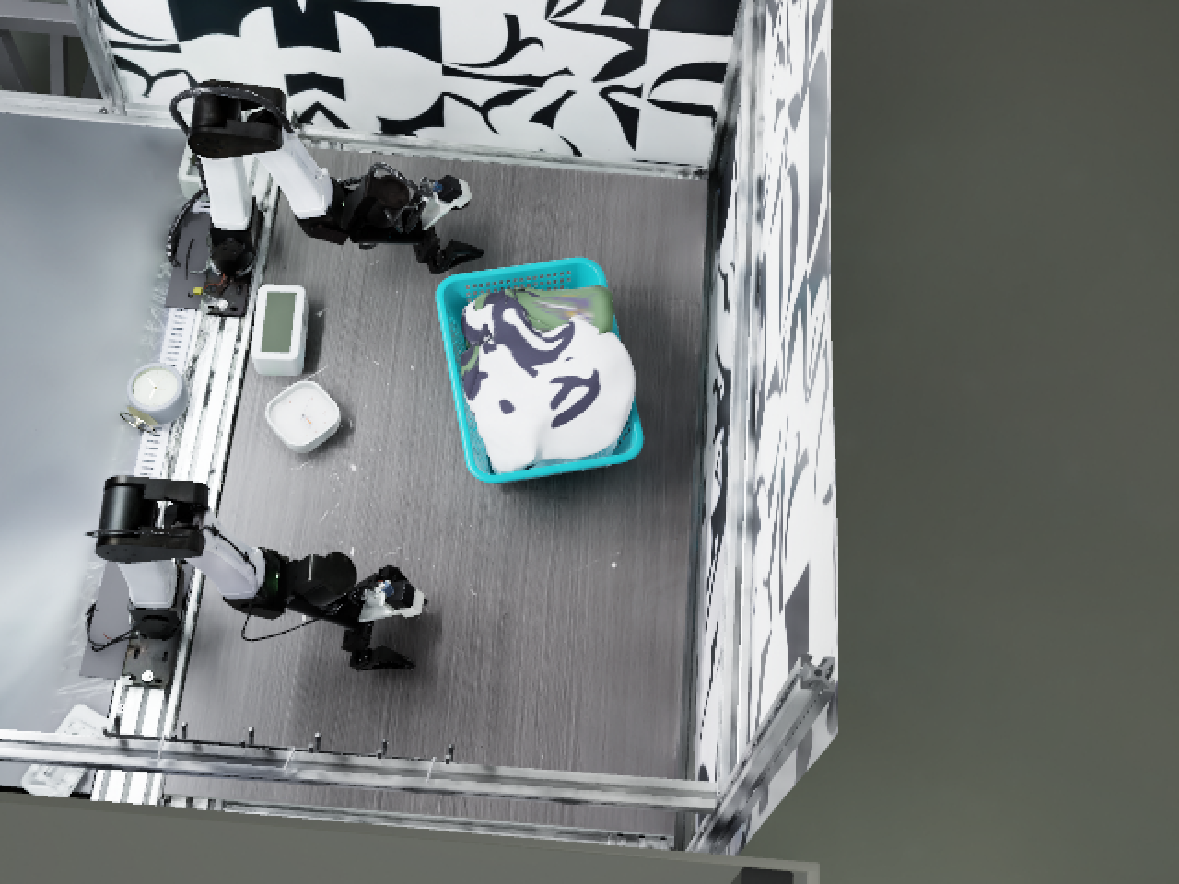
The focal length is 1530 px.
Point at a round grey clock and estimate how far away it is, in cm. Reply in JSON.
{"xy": [163, 404], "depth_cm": 230.5}
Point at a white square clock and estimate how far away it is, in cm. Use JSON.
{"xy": [290, 409], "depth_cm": 232.5}
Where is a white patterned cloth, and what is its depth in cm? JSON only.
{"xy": [573, 418], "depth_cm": 225.6}
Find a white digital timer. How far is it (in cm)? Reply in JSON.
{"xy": [284, 347], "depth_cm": 235.6}
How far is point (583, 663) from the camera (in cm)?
221.8
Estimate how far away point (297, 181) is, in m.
2.227
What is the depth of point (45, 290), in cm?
243.9
